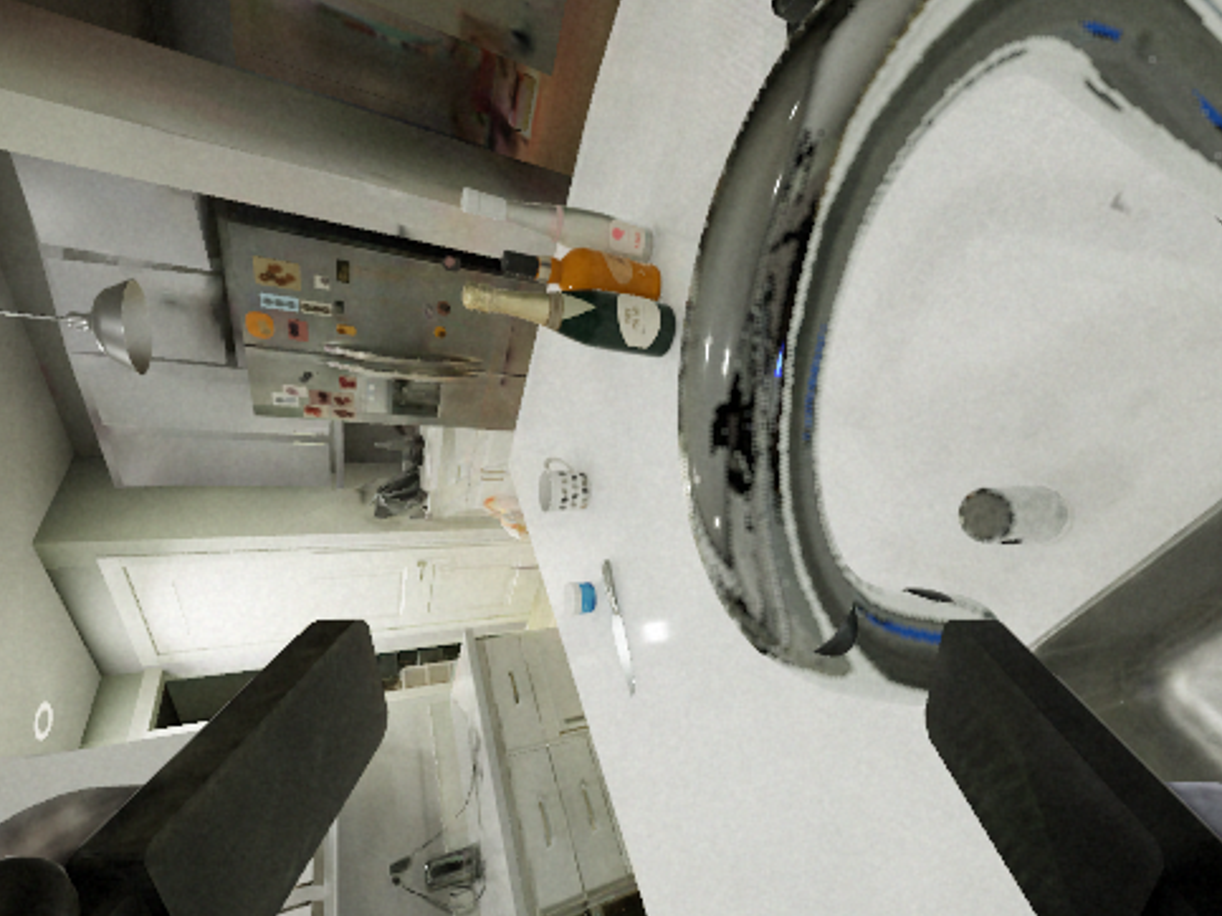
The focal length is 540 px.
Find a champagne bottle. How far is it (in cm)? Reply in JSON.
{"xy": [593, 309], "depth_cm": 79.0}
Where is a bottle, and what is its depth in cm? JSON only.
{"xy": [560, 229], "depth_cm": 84.7}
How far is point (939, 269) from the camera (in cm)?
48.2
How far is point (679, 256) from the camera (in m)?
0.854
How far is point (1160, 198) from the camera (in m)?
0.352
